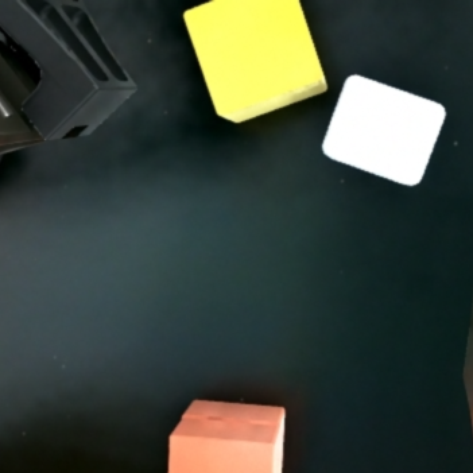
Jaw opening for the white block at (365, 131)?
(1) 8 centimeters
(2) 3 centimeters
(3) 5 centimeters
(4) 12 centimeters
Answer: (2) 3 centimeters
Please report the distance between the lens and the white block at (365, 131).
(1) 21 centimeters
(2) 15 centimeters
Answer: (1) 21 centimeters
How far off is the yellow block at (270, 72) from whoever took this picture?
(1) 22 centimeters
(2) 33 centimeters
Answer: (1) 22 centimeters
